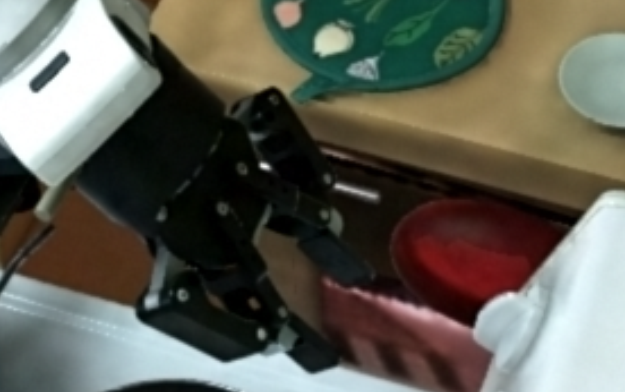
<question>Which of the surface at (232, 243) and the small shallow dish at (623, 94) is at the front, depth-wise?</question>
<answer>The surface at (232, 243).</answer>
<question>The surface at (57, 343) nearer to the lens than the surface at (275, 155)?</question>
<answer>No.</answer>
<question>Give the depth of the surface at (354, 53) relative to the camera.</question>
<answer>Approximately 1.29 metres.</answer>
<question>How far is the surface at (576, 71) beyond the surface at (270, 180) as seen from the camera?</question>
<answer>Approximately 0.47 metres.</answer>
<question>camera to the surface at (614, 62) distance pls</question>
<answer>Approximately 1.29 metres.</answer>
